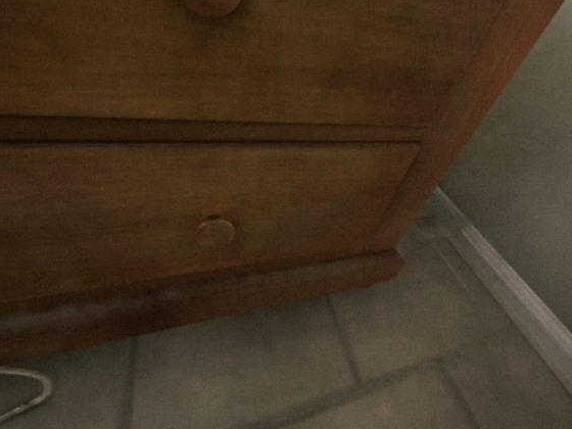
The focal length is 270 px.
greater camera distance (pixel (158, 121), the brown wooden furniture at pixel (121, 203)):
The brown wooden furniture at pixel (121, 203).
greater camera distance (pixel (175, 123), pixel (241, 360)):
Pixel (241, 360).
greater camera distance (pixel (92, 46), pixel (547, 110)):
Pixel (547, 110).
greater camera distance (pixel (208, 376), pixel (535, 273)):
Pixel (535, 273).
